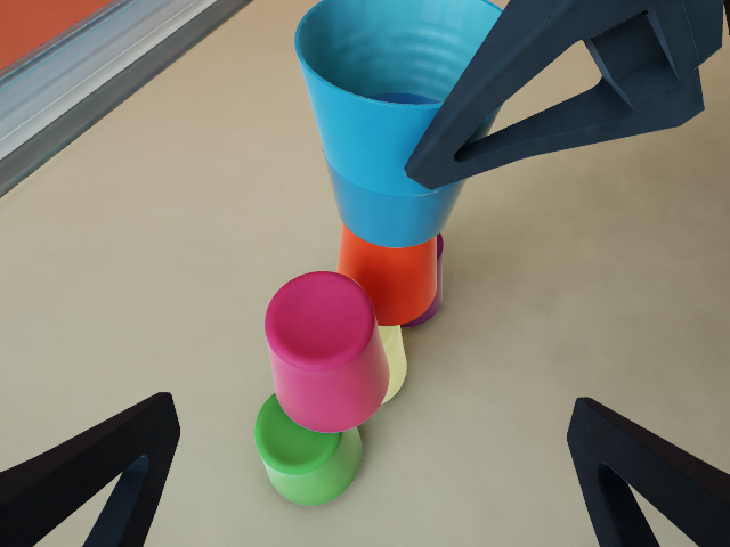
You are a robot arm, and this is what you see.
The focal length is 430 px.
> Please tell me the depth of the pink plastic cup @ (301, 331) as seen from the camera. Give it in mm.
212
> is the gripper right of the pink plastic cup @ (301, 331)
yes
> In this wrist-cam shot, is the green plastic cup @ (290, 451) on the left or the right side of the fingers?
left
> What's the z-distance of the point at (382, 294) from the camera, in mm?
278
